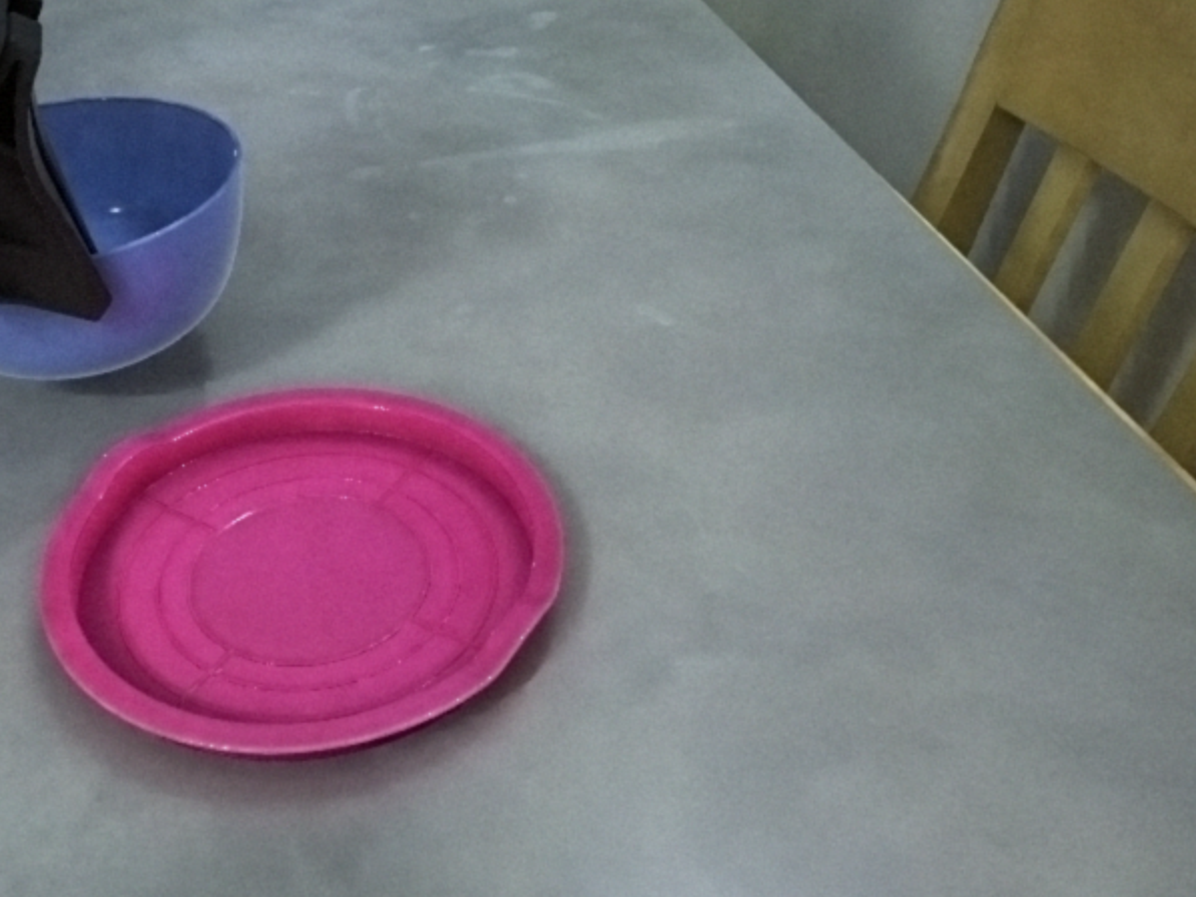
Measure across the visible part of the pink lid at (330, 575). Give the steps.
Real size ~ 17.3 cm
Edge pixels: (40, 575), (560, 575)
Size in the image = 560 - 40 = 520 px
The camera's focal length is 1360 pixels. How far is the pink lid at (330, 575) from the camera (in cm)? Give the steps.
Depth = focal length * real size / size in the image = 1360 * 17.3 / 520 = 45.2 cm
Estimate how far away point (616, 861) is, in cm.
37.5
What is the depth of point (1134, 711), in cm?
41.8
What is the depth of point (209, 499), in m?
0.505
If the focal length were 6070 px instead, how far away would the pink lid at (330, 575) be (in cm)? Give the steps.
Depth = focal length * real size / size in the image = 6070 * 17.3 / 520 = 201.9 cm
